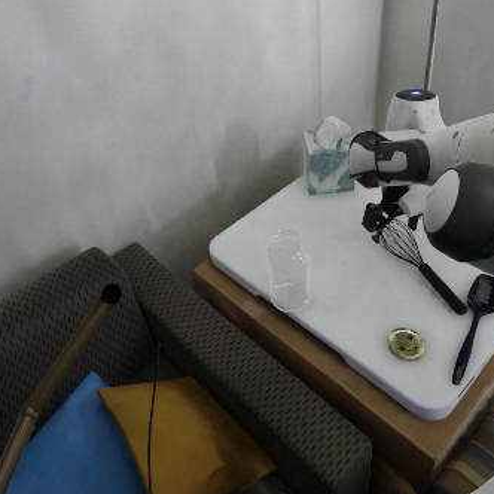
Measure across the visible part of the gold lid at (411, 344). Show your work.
Physical span ≈ 6.7 cm
Edges: (387, 344), (425, 344)
Span in pixels = 425 − 387 = 38 px
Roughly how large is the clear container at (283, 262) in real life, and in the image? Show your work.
Physical span ≈ 17.4 cm
Edges: (287, 227), (290, 312)
Span in pixels = √((290 − 287)² + (312 − 227)²) = 85 px
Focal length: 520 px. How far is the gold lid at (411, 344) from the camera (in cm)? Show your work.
Distance from the camera = focal length × physical span ÷ span in pixels = 520 × 6.7 ÷ 38 = 91.7 cm
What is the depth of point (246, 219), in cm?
129.3
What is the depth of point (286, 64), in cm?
149.6
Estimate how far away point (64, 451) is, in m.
1.003
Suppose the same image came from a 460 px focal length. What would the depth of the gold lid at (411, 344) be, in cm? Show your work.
Distance from the camera = focal length × physical span ÷ span in pixels = 460 × 6.7 ÷ 38 = 81.1 cm
